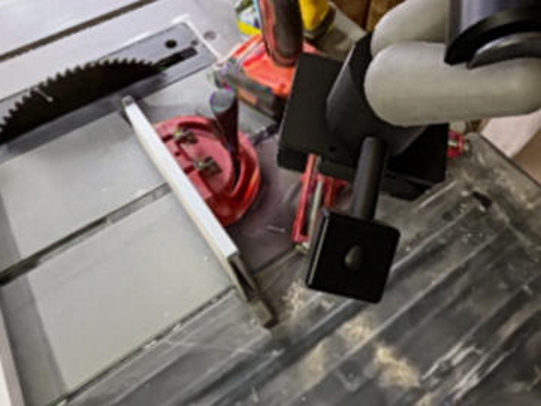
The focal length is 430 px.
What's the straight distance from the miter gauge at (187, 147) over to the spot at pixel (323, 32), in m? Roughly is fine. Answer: 0.23 m
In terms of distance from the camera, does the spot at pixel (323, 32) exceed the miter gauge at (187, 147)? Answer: yes
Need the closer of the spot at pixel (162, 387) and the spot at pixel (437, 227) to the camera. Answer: the spot at pixel (162, 387)
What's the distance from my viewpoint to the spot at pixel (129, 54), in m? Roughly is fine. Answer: 0.54 m
